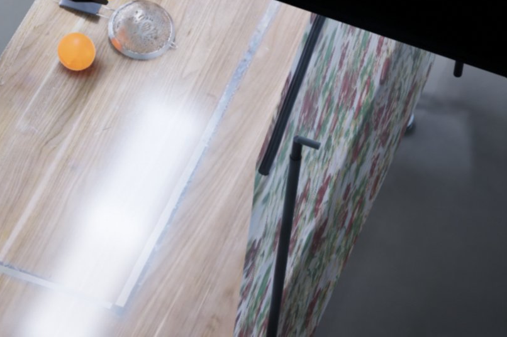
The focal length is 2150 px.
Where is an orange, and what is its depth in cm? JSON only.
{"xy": [72, 56], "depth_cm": 437.3}
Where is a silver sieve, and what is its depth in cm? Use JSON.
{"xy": [87, 7], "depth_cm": 449.8}
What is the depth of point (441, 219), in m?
5.260
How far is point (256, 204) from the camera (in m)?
3.335
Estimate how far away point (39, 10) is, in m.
4.519
